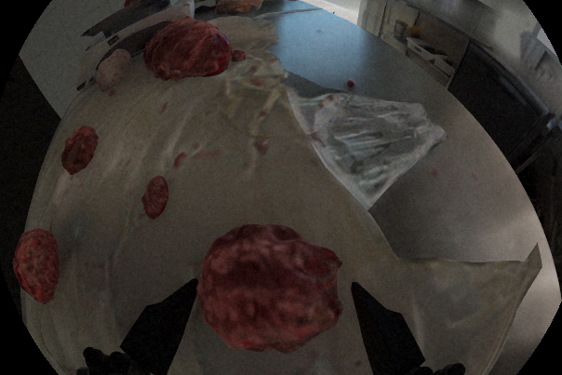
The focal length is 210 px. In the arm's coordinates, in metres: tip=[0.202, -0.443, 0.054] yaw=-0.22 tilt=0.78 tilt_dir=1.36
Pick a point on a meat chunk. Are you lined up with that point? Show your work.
Meat chunk: at (84, 138)
Where the gripper would land if lowered straight down: (275, 282)
Error right in the picture ≈ -0.245 m
Error up in the picture ≈ 0.121 m
Picture right, in the arm's axes = (cos(yaw), sin(yaw)) = (cos(-0.22), sin(-0.22)) = (0.976, -0.218)
Picture up, in the arm's axes = (-sin(yaw), cos(yaw)) = (0.218, 0.976)
Move = error right · picture right + error up · picture up = -0.245 · (0.976, -0.218) + 0.121 · (0.218, 0.976) = (-0.213, 0.172) m
Target = tip + move = (0.202, -0.443) + (-0.213, 0.172) = (-0.011, -0.271) m
Distance to move = √((-0.213)² + 0.172²) = 0.274 m
Lined up (within 0.02 m)? 0.274 ≥ 0.02, so no
